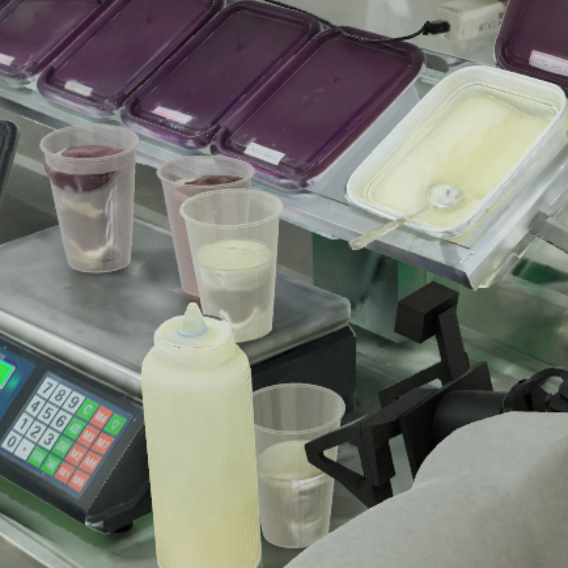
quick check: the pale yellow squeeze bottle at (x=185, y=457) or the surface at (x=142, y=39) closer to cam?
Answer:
The pale yellow squeeze bottle at (x=185, y=457)
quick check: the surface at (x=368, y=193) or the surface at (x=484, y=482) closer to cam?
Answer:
The surface at (x=484, y=482)
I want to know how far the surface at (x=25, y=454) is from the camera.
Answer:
1.39 metres
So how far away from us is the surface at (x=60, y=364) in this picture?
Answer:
1.43 metres
